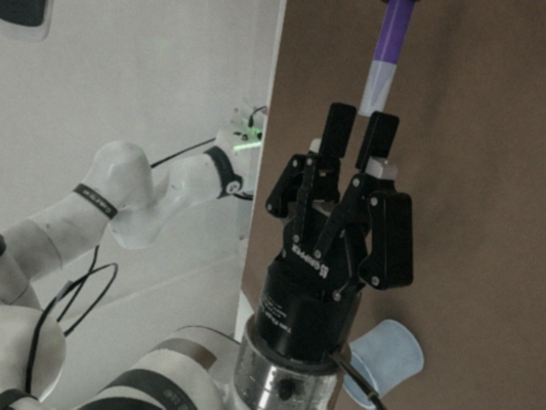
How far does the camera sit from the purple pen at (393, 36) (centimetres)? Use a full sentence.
The camera's distance to the purple pen at (393, 36) comes out to 23.0 cm.
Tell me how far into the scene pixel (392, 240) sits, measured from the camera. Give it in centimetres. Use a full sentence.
Pixel (392, 240) appears at a camera distance of 22.3 cm.
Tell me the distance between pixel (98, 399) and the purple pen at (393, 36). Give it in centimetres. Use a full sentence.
The 3D distance between pixel (98, 399) and the purple pen at (393, 36) comes to 32.0 cm.
